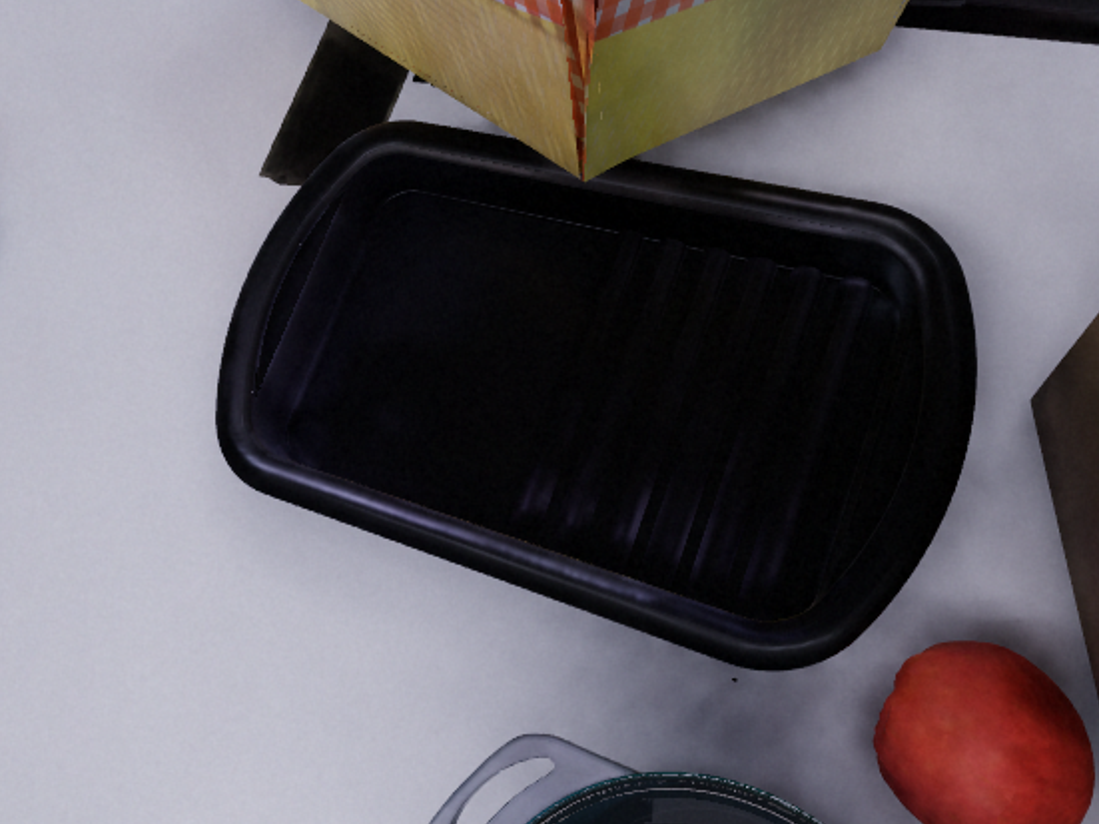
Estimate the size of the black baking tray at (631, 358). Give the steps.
Actual size ≈ 25.4 cm
Opposite edges: (267, 237), (955, 487)
Size in the image = √((955 − 267)² + (487 − 237)²) = 732 px
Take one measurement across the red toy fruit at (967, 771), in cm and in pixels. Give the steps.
Actual size ≈ 5.0 cm
Opposite edges: (921, 822), (1050, 680)
Size in the image = √((1050 − 921)² + (822 − 680)²) = 192 px
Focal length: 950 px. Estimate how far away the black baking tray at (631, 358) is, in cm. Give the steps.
Distance = focal length × actual size / size in the image = 950 × 25.4 / 732 = 33.0 cm
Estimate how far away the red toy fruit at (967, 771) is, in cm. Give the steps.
Distance = focal length × actual size / size in the image = 950 × 5.0 / 192 = 24.7 cm
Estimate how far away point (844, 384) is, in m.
0.315
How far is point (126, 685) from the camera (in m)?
0.361
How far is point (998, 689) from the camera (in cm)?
24.2
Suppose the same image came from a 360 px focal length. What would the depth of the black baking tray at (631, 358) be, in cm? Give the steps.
Distance = focal length × actual size / size in the image = 360 × 25.4 / 732 = 12.5 cm
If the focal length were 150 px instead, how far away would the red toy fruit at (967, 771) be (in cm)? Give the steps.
Distance = focal length × actual size / size in the image = 150 × 5.0 / 192 = 3.9 cm
